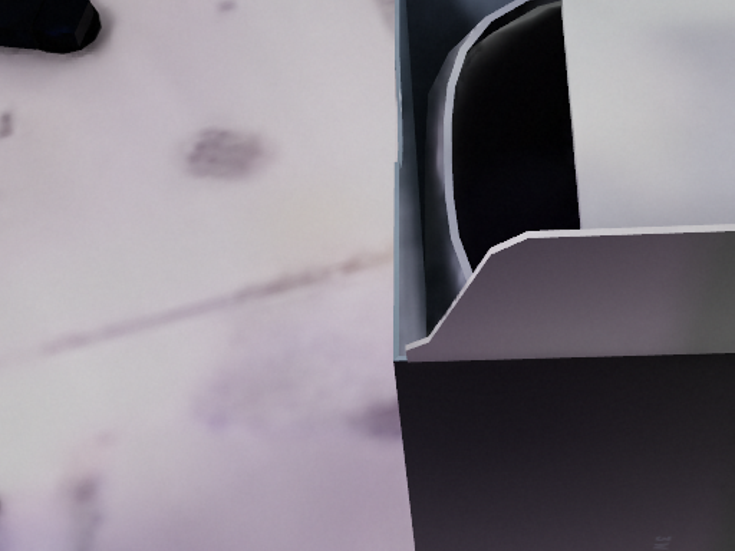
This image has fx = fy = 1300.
Input: depth from camera for the black cord at (x=35, y=10)
I need it in m.
Output: 0.326
Input: How far is the spot at pixel (x=666, y=531) from where the picture was taken? I need it in m.
Output: 0.172
Input: In this picture, how far from the camera is the spot at pixel (x=679, y=292)? I need it in m.
Output: 0.119
